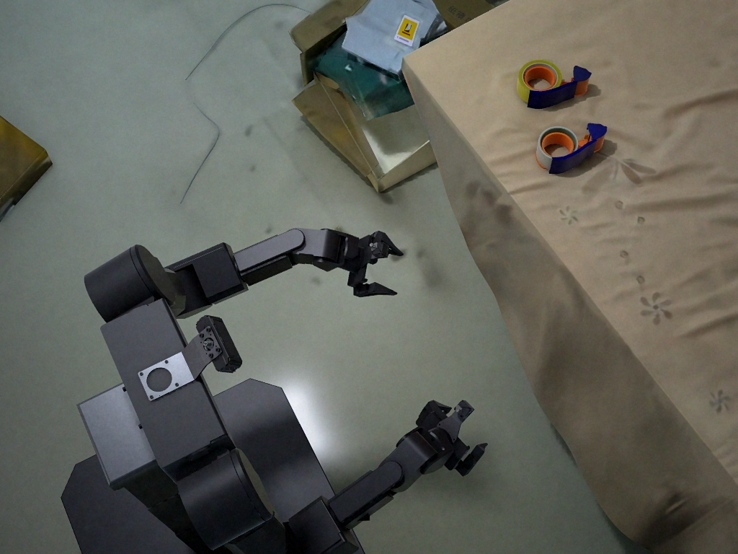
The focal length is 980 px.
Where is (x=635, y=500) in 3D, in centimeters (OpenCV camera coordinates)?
(61.4, 51.6, 226.8)

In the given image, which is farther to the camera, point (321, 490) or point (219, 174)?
point (219, 174)

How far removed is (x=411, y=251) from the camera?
2941 mm

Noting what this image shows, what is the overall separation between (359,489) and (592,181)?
0.86 m

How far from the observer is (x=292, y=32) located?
293.1cm

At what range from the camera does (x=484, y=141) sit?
87.06 inches

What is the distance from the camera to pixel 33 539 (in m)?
2.63

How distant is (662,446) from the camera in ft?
6.88

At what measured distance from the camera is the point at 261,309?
2.88m

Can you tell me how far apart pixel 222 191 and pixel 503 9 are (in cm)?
110.5

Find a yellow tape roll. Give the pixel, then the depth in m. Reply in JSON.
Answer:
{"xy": [522, 86], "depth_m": 2.212}

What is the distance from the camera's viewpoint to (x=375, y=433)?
2711mm

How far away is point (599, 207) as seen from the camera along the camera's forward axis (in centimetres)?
213.0

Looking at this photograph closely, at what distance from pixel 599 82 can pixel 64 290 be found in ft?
5.44

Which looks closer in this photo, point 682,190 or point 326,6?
point 682,190

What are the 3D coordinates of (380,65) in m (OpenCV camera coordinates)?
(0.034, -0.604, 2.810)

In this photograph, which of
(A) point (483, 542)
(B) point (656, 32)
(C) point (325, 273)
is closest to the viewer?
(B) point (656, 32)

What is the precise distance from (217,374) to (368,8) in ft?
3.78
